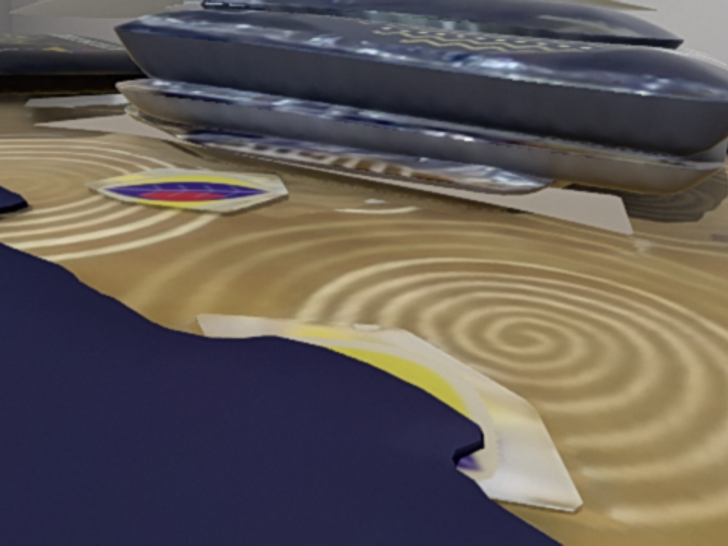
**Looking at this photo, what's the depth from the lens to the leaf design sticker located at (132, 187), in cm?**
It's 27.3 cm away.

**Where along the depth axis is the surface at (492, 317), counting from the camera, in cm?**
I'd estimate 19.4 cm.

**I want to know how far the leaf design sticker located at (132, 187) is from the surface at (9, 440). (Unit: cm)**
About 17.3 cm apart.

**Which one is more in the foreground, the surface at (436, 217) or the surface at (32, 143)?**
The surface at (436, 217) is closer.

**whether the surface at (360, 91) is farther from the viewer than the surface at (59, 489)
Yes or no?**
yes

